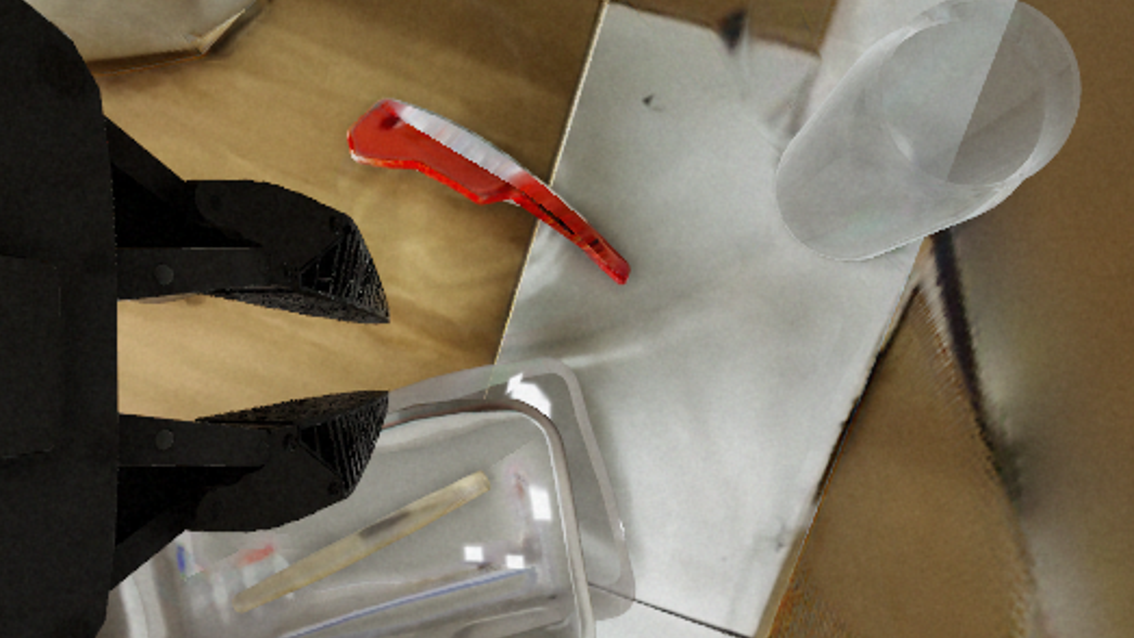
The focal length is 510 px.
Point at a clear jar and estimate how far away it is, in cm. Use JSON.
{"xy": [877, 150], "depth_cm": 18.2}
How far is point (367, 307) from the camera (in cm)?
16.2
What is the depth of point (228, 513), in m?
0.104
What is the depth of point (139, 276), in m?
0.084
